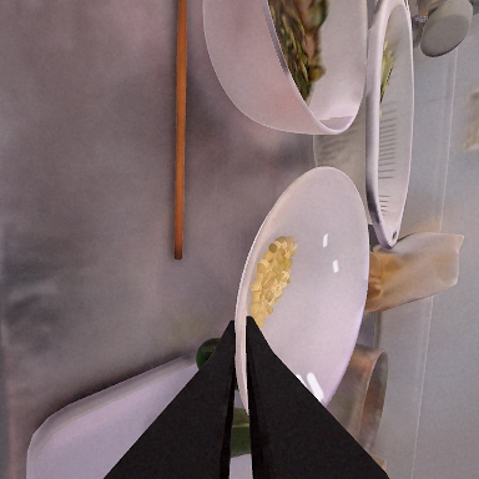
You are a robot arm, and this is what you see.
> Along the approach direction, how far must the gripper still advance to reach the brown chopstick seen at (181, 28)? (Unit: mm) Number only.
128
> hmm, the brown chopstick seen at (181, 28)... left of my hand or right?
left
